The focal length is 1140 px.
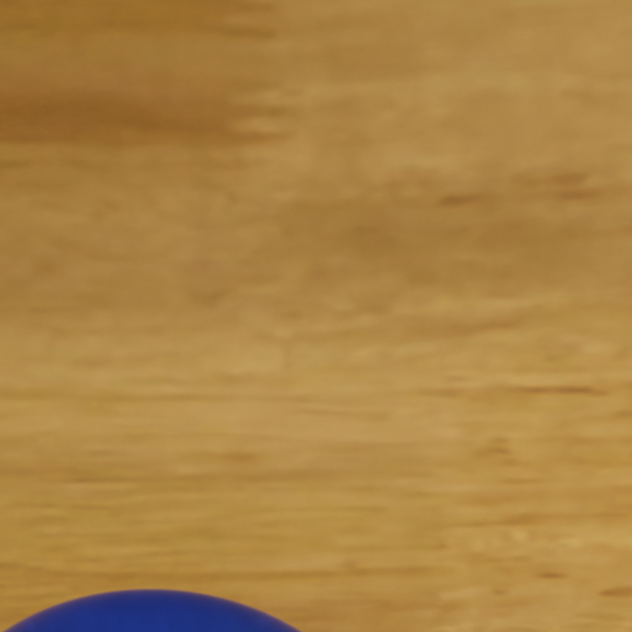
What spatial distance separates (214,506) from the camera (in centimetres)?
16.5

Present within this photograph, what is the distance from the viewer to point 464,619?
17.5cm

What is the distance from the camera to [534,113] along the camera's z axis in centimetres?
14.2

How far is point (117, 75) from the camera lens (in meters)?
0.138

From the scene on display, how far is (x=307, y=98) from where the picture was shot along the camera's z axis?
0.140 metres

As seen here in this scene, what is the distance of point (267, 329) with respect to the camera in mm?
153

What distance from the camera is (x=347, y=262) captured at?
0.149 metres

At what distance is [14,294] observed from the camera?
0.150m

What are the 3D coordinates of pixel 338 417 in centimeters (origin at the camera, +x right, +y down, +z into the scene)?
(0.3, 1.4, 15.9)

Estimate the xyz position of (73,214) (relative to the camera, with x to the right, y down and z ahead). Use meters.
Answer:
(-0.031, -0.013, 0.145)

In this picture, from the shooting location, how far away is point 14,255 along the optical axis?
0.147 m

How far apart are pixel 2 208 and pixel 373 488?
6.5 centimetres

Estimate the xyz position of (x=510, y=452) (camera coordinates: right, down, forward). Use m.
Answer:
(0.027, 0.019, 0.162)
